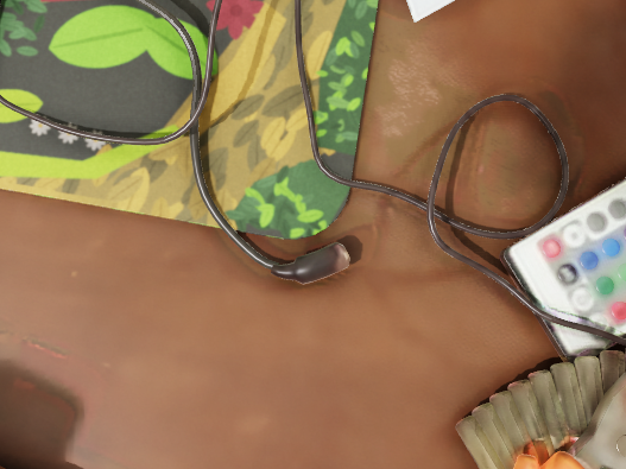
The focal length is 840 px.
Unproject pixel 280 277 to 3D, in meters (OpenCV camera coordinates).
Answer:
(-0.012, 0.016, 0.321)

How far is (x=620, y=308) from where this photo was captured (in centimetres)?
33.1

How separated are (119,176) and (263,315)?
0.078 metres

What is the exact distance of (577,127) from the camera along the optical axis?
34.7 centimetres

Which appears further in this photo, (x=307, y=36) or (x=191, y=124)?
(x=307, y=36)

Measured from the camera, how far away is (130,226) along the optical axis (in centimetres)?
32.5

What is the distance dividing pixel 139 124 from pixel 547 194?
16.5 cm

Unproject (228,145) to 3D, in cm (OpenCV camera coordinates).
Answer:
(-3.3, -3.5, 33.0)

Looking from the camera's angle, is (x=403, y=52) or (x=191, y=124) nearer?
(x=191, y=124)

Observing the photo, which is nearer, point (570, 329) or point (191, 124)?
point (191, 124)

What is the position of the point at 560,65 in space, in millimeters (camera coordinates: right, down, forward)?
(101, -69, 350)

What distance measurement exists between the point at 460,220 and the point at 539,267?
0.035 meters

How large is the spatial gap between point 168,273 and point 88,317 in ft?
0.114

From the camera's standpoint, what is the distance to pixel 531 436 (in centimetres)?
31.5

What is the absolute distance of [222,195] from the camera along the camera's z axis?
1.074 ft

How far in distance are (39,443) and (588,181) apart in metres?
0.238

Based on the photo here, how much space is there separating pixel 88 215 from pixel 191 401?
8.3cm

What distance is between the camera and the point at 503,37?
35.0 cm

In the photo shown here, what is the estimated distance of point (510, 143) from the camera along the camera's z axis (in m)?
0.344

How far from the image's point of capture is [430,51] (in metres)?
0.346

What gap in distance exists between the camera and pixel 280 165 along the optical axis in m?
0.331
